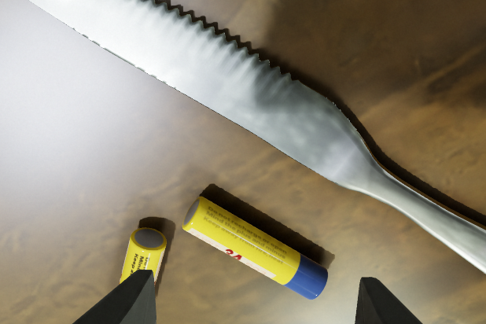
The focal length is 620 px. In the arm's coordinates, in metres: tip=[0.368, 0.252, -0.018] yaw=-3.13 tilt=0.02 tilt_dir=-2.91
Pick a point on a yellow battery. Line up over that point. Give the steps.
Yellow battery: pixel (233, 243)
Going straight down, the gripper lands at: (257, 154)
Error right in the picture ≈ -0.006 m
Error up in the picture ≈ -0.022 m
Picture right, in the arm's axes = (cos(yaw), sin(yaw)) = (cos(-3.13), sin(-3.13)) = (-1.000, -0.012)
Picture up, in the arm's axes = (-sin(yaw), cos(yaw)) = (0.012, -1.000)
Move = error right × picture right + error up × picture up = -0.006 × (-1.000, -0.012) + (-0.022) × (0.012, -1.000) = (0.006, 0.022) m
New position = tip + move = (0.368, 0.252) + (0.006, 0.022) = (0.374, 0.274) m
Length of the move = √(0.006² + 0.022²) = 0.023 m
Lined up to begin with (within 0.02 m)? 0.023 ≥ 0.02, so no
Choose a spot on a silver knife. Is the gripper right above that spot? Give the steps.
Silver knife: pixel (284, 112)
Going straight down, the gripper lands at: (257, 154)
Error right in the picture ≈ 0.006 m
Error up in the picture ≈ 0.014 m
Picture right, in the arm's axes = (cos(yaw), sin(yaw)) = (cos(-3.13), sin(-3.13)) = (-1.000, -0.012)
Picture up, in the arm's axes = (-sin(yaw), cos(yaw)) = (0.012, -1.000)
Move = error right × picture right + error up × picture up = 0.006 × (-1.000, -0.012) + 0.014 × (0.012, -1.000) = (-0.006, -0.014) m
New position = tip + move = (0.368, 0.252) + (-0.006, -0.014) = (0.362, 0.238) m
Length of the move = √((-0.006)² + (-0.014)²) = 0.015 m
Lined up (within 0.02 m)? 0.015 < 0.02, so yes
